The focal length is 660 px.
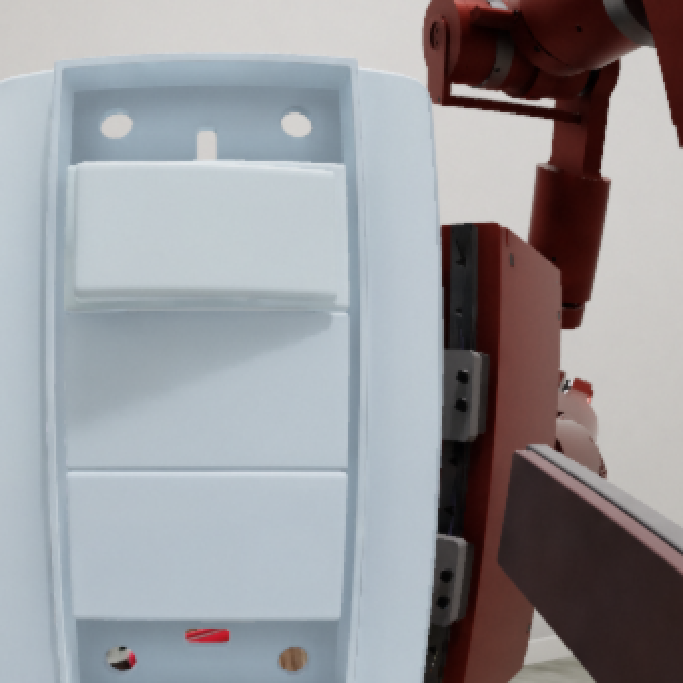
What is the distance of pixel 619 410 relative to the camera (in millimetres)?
1588

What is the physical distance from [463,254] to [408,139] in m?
0.10

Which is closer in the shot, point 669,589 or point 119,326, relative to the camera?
point 669,589

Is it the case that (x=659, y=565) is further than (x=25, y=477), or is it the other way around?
(x=25, y=477)

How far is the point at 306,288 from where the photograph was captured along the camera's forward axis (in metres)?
0.10

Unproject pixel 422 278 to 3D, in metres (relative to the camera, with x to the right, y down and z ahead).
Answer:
(0.013, -0.011, 0.109)

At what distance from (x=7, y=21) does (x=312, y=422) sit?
166.6 centimetres

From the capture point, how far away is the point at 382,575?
0.341ft

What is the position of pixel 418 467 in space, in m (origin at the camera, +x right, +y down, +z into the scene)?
(0.013, 0.020, 0.106)

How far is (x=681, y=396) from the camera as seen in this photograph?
161.6 centimetres

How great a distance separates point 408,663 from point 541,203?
509 millimetres

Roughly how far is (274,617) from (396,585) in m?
0.02

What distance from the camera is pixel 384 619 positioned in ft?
0.34

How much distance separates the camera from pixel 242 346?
0.321 ft

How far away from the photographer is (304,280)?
0.10 m

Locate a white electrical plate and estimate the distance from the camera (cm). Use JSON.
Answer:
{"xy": [270, 392], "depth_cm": 9.8}

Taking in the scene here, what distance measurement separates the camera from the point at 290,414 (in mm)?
98
